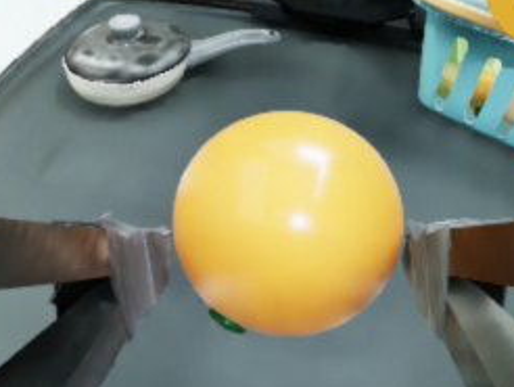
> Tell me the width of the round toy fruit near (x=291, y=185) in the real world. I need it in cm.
Probably around 5.1 cm.
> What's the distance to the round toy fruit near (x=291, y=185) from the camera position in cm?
Around 8.3 cm.
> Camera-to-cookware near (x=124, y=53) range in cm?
Roughly 32.7 cm.
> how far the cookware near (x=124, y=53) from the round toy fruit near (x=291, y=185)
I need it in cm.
Looks like 29.7 cm.
